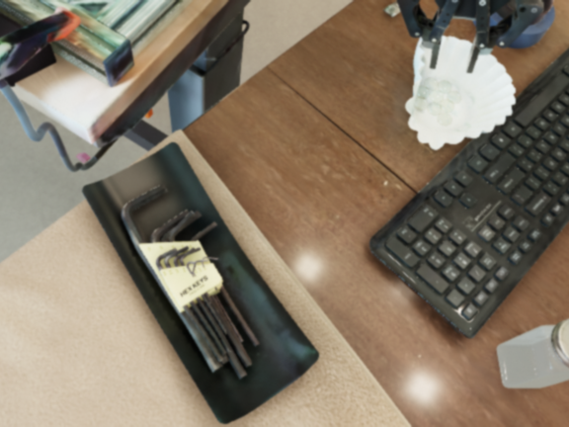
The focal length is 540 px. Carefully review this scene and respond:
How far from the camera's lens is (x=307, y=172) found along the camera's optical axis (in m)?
0.599

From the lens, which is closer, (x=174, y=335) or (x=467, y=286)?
(x=174, y=335)

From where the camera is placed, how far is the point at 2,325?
1.596 ft

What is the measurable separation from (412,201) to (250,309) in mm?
214

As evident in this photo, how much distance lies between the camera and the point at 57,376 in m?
0.476

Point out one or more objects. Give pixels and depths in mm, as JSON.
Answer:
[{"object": "black keyboard", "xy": [538, 151], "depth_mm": 629}, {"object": "cord", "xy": [7, 91], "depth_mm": 517}]

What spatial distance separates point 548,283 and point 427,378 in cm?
17.9

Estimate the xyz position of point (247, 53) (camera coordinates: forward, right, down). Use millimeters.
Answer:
(1617, -110, -475)

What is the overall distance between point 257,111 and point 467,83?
0.870 feet

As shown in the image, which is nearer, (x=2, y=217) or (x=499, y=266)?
(x=499, y=266)

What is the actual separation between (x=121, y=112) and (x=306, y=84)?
21.6 cm

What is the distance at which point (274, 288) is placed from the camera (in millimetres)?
532

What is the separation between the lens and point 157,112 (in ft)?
4.905

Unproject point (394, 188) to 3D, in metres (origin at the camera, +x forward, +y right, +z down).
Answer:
(0.604, 0.124, -0.028)

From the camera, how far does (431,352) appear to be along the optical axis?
20.90 inches

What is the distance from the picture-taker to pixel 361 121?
637mm

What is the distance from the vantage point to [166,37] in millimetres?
612

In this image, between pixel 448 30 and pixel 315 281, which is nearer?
pixel 315 281
